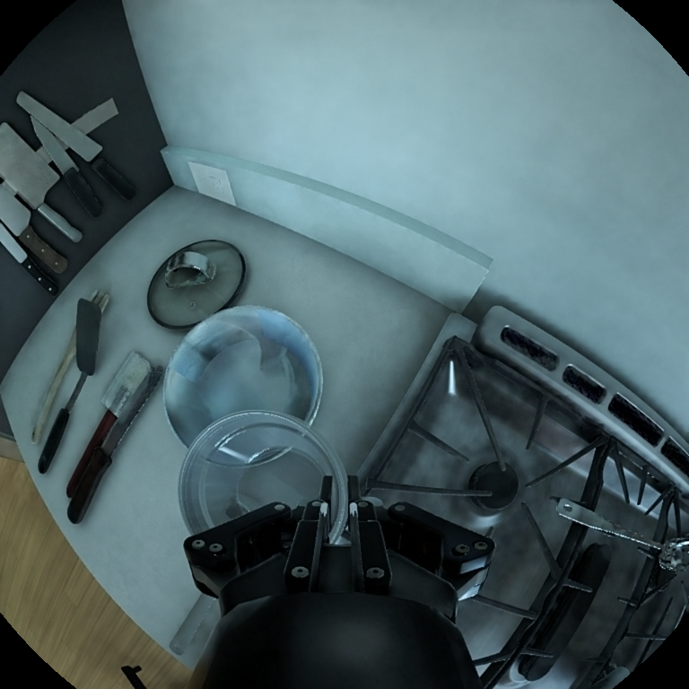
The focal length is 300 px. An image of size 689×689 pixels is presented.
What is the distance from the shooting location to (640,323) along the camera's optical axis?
0.231 meters

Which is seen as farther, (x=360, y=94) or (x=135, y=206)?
(x=135, y=206)

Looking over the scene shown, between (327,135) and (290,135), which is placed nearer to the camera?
(327,135)

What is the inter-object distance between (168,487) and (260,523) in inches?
10.60

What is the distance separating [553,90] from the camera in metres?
0.136

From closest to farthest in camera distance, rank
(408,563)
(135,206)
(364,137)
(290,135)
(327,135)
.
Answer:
(408,563) < (364,137) < (327,135) < (290,135) < (135,206)

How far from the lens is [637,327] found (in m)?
0.237

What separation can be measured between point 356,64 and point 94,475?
0.573m

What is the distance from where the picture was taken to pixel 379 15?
15.1 centimetres

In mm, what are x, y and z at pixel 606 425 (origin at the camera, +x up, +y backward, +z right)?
(-109, -285, 353)

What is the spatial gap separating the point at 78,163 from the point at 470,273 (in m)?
0.685

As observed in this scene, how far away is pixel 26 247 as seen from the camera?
0.307 m

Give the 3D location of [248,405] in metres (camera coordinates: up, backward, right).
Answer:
(-0.073, -0.338, -0.113)

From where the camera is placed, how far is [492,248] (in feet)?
1.021

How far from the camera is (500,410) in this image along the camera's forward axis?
0.359 m

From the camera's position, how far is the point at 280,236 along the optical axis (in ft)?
1.528

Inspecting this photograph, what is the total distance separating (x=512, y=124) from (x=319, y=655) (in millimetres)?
329
